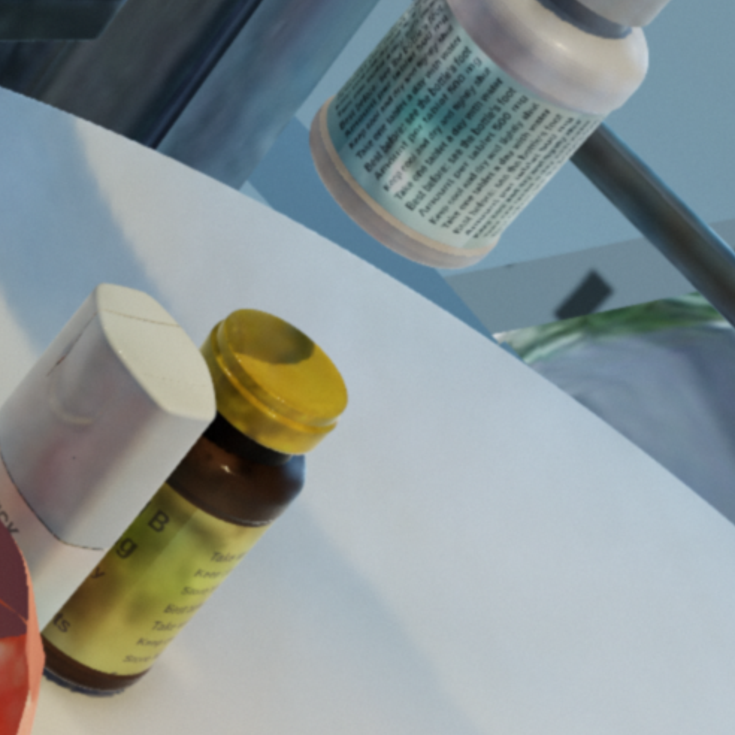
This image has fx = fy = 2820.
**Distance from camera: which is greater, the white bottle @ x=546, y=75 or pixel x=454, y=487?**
Pixel x=454, y=487

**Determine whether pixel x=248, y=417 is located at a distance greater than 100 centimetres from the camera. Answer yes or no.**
No

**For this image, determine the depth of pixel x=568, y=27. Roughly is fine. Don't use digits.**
Sixty-six centimetres

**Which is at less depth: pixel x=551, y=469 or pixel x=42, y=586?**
Pixel x=42, y=586

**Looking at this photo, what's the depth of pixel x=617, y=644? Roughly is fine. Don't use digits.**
Ninety-seven centimetres

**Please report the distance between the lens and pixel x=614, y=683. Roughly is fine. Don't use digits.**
Ninety-five centimetres

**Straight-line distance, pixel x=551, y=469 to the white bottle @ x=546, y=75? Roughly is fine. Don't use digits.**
Forty centimetres

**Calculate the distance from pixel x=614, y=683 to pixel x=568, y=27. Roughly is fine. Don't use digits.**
Thirty-five centimetres

